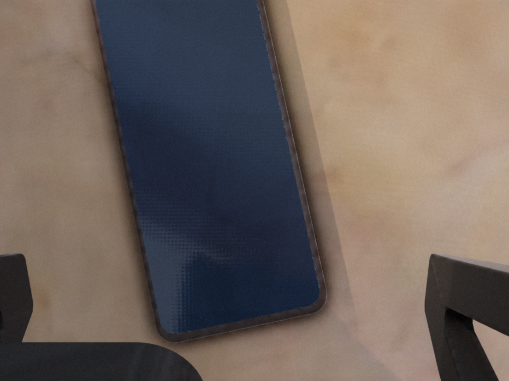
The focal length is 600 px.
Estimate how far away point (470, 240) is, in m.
0.27
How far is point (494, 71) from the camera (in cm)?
27.8
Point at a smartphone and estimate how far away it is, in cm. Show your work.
Position in the image: (204, 92)
Endpoints: (124, 173), (293, 139)
Size in pixels = √((293 - 124)² + (173 - 139)²) = 172 px
Actual size ≈ 7.7 cm
Depth = focal length × actual size / size in pixels = 600 × 7.7 / 172 = 26.9 cm
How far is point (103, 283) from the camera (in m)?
0.28
